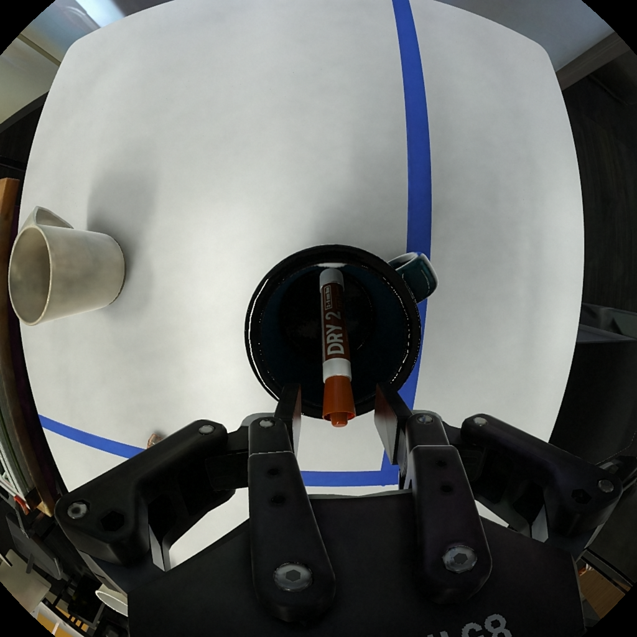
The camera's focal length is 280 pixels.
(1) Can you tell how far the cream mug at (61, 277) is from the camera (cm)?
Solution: I'd estimate 14.7 cm.
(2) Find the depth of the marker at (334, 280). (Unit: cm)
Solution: 20.8 cm from the camera.
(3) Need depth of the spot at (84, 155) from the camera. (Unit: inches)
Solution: I'd estimate 8.4 in.
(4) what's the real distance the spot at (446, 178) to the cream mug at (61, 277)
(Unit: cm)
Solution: The distance is about 33.8 cm.
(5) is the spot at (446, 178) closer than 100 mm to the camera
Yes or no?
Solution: no
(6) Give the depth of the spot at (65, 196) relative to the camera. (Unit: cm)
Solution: It's roughly 22.0 cm from the lens.
